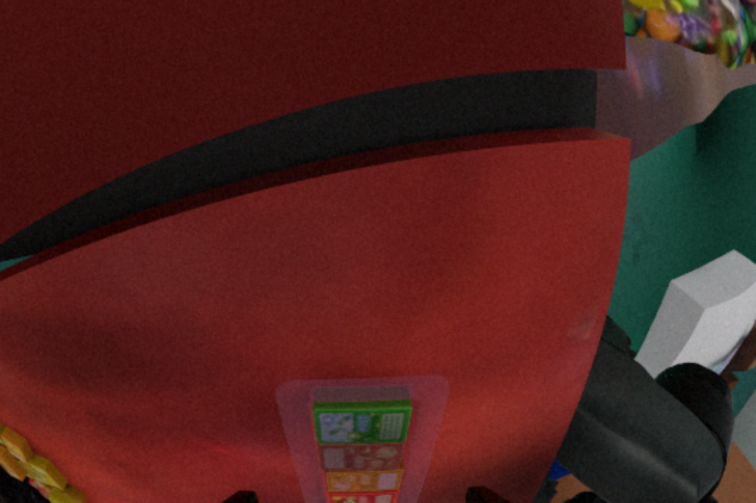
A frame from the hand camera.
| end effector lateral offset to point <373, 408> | Right by 0.3 cm. |
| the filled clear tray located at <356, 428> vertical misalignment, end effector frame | Up by 1.6 cm. |
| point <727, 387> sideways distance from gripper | Right by 27.9 cm. |
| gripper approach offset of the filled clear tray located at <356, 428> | 1.1 cm. |
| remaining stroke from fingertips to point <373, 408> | 0.9 cm. |
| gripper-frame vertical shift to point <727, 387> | Down by 3.9 cm. |
